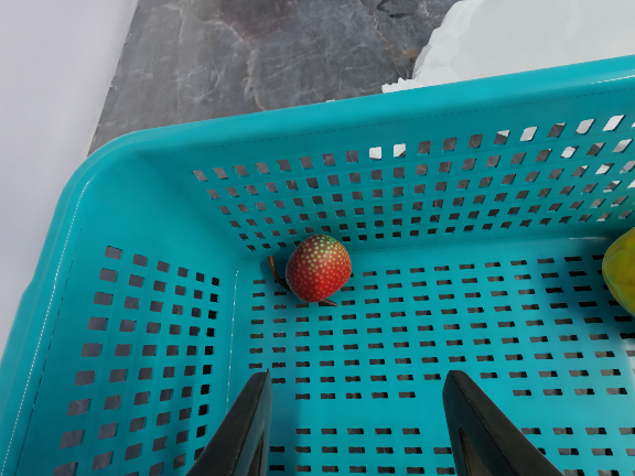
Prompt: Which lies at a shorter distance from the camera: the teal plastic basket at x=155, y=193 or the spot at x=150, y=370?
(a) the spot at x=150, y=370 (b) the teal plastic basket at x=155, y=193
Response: b

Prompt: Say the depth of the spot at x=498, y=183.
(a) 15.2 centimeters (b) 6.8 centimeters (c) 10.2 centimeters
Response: a

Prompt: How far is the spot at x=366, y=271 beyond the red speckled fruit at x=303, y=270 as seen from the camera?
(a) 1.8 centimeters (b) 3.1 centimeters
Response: b

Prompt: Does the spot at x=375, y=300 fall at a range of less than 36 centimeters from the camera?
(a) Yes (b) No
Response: a

